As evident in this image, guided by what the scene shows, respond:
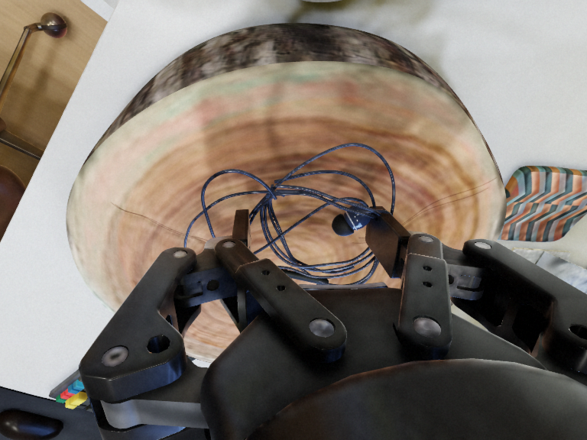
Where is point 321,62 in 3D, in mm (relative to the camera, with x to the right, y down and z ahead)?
(13, -79, 157)

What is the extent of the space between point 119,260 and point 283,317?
20.3 cm

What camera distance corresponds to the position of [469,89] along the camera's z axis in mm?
253

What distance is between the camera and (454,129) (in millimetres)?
191

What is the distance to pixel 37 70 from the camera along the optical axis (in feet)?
2.605

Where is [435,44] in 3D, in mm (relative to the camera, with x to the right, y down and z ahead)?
(96, -122, 227)

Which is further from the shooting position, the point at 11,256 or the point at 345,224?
the point at 11,256

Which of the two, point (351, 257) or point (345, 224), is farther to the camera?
point (351, 257)

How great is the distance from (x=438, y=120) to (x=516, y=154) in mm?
164

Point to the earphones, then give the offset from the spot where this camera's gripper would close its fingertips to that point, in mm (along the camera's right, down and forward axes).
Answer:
[358, 216], offset (26, -2, -12)

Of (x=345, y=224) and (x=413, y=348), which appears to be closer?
(x=413, y=348)

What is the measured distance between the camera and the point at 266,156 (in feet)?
0.595

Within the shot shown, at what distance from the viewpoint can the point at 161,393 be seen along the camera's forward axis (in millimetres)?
71

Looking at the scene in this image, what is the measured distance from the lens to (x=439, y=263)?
105 millimetres

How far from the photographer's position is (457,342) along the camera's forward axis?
3.25 inches

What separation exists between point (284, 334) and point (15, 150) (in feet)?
4.167

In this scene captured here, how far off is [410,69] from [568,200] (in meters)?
0.270

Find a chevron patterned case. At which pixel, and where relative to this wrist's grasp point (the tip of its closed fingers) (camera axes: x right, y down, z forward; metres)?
[560, 202], offset (0.253, -0.018, 0.160)

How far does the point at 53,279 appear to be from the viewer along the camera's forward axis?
0.320 m

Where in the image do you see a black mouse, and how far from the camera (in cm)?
(20,428), 50.4 cm
